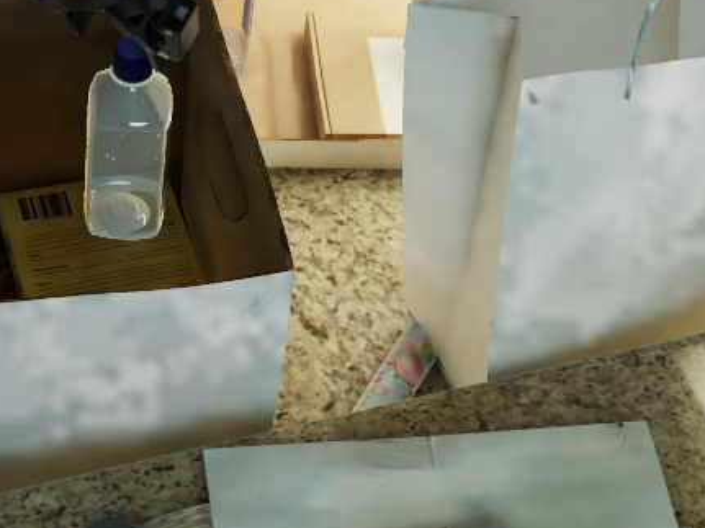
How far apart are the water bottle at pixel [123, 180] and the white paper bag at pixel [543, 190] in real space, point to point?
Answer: 0.35 metres
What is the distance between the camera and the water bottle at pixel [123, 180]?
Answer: 1.45 metres
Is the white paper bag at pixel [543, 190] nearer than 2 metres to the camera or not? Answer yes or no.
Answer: yes
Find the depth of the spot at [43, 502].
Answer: 1.25 metres
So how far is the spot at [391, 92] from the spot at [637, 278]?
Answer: 0.37 metres
